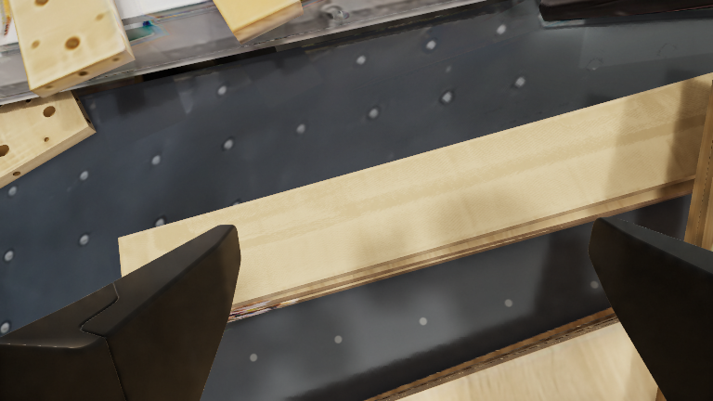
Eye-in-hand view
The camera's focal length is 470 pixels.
* **the undrilled light wood board located at (589, 160) sideways distance from gripper:** Right by 193 millimeters.
* **left/right shift for the stack board located at (567, 221):** Right by 173 millimeters.
* **jaw alignment to the surface at (153, 15):** Left by 212 millimeters, up by 23 millimeters.
